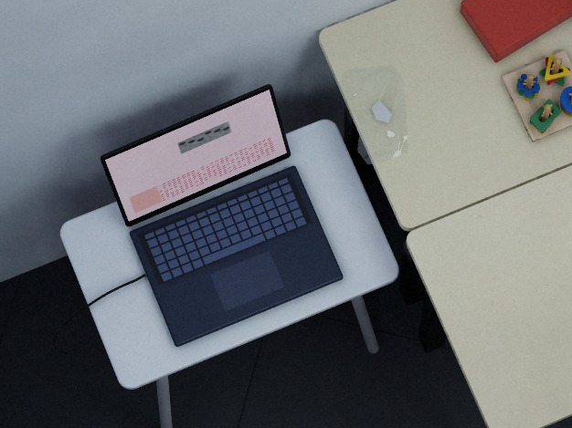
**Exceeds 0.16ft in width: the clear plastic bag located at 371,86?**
yes

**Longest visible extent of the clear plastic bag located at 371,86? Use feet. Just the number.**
0.5

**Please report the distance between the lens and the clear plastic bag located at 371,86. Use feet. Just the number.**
13.1

